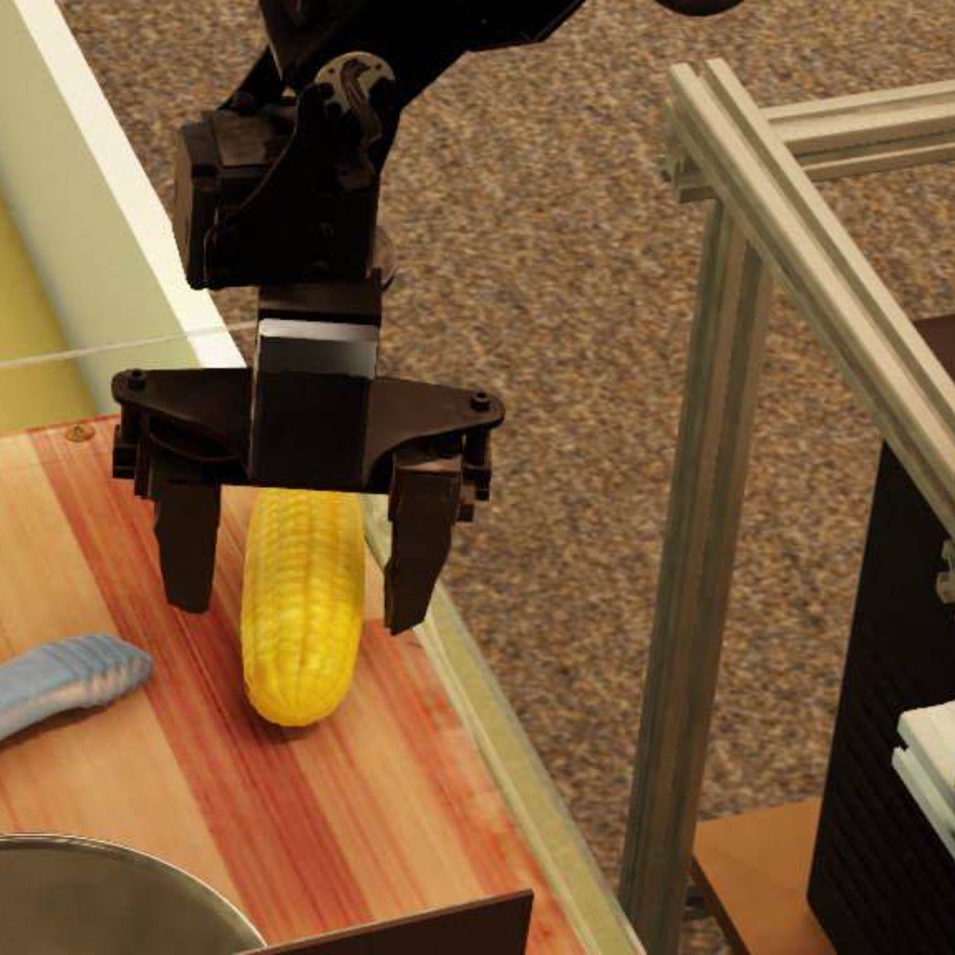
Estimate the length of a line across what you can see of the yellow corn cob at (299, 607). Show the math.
Real size ~ 3.2 cm
Endpoints: (242, 604), (363, 611)
Size in the image = sqrt((363 - 242)**2 + (611 - 604)**2) = 121 px
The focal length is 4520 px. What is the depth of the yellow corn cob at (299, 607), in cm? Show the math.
Depth = focal length * real size / size in the image = 4520 * 3.2 / 121 = 119.5 cm
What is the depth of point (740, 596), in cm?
204.8
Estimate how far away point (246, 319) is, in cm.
218.0
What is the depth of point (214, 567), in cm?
122.4
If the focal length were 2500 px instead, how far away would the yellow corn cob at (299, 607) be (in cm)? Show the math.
Depth = focal length * real size / size in the image = 2500 * 3.2 / 121 = 66.1 cm
